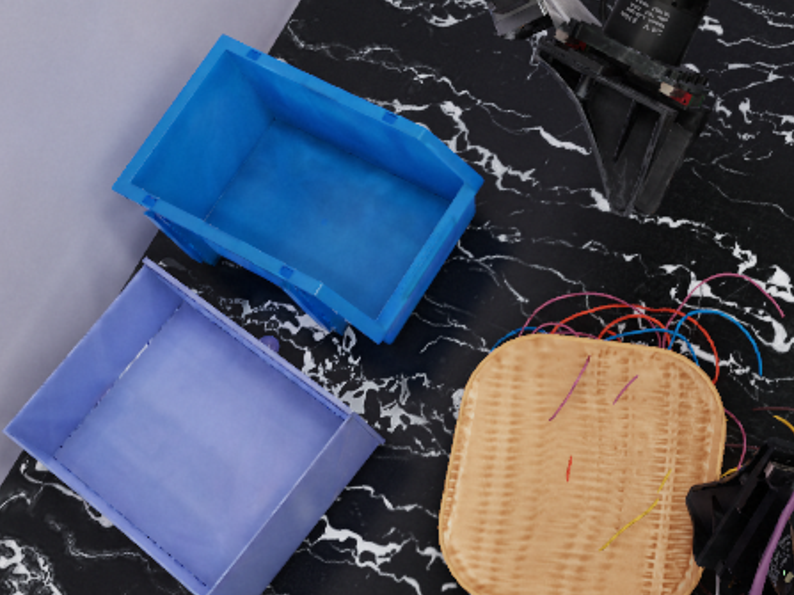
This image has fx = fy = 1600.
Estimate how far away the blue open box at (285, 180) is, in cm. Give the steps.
Physical size ≈ 24.9 cm
Edge pixels: (163, 114), (441, 264)
Size in pixels = √((441 - 163)² + (264 - 114)²) = 316 px
Distance from the camera = focal length · physical size / size in pixels = 1600 · 24.9 / 316 = 126.1 cm
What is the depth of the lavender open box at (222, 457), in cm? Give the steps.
Physical size ≈ 23.7 cm
Edge pixels: (79, 339), (310, 529)
Size in pixels = √((310 - 79)² + (529 - 339)²) = 299 px
Distance from the camera = focal length · physical size / size in pixels = 1600 · 23.7 / 299 = 126.8 cm
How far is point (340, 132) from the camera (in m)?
1.295
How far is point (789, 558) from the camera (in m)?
0.982
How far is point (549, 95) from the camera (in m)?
1.325
